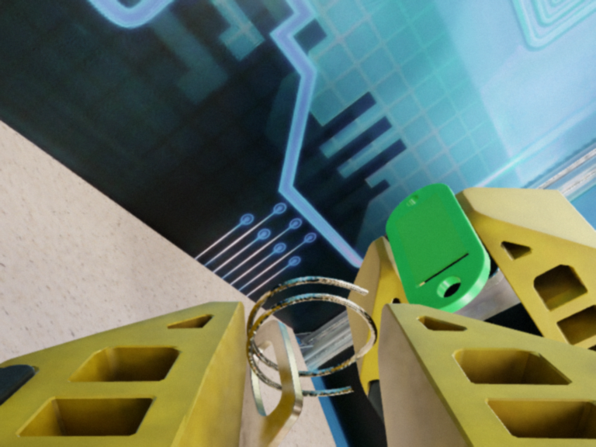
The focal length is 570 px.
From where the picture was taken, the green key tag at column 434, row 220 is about 14.6 cm away.
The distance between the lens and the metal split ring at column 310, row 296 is 8.5 cm.
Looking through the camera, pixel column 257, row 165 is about 65.9 cm away.
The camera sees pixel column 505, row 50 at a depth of 66.3 cm.
